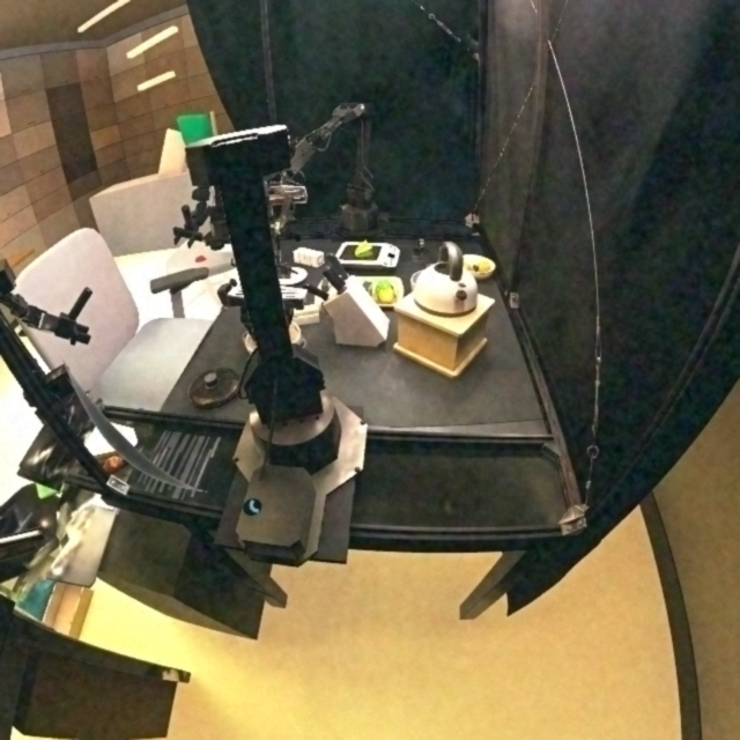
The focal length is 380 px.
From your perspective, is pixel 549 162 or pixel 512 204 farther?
pixel 512 204

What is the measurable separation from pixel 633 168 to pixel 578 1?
0.345m

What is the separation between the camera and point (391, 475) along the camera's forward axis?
1.842 feet

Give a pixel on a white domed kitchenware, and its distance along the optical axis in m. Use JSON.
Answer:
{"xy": [436, 295], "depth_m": 0.656}

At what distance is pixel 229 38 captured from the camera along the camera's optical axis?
915 mm

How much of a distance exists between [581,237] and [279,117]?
1152 millimetres

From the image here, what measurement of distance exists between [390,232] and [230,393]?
2.701ft

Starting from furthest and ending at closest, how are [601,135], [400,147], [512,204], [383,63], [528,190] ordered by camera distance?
[400,147] > [383,63] > [512,204] > [528,190] > [601,135]

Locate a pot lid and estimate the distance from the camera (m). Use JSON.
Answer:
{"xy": [209, 387], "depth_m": 0.688}

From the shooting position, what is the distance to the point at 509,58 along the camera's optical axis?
2.353ft

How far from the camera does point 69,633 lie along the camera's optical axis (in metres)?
0.793

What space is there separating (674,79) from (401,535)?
2.124 feet

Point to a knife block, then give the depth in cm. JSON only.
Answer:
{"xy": [354, 324], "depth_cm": 75.4}

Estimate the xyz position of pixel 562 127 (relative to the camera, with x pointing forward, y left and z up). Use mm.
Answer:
(517, -348, 438)

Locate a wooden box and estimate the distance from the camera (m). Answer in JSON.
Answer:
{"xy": [443, 350], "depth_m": 0.698}

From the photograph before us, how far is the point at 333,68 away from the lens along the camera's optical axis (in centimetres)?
99.8

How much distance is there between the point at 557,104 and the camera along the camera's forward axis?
1.687 feet

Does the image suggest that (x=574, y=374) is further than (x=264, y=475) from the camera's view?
Yes

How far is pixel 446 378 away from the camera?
2.348ft

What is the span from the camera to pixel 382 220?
4.289ft

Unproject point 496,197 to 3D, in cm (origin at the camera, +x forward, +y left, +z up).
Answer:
(103.1, -39.1, 53.4)
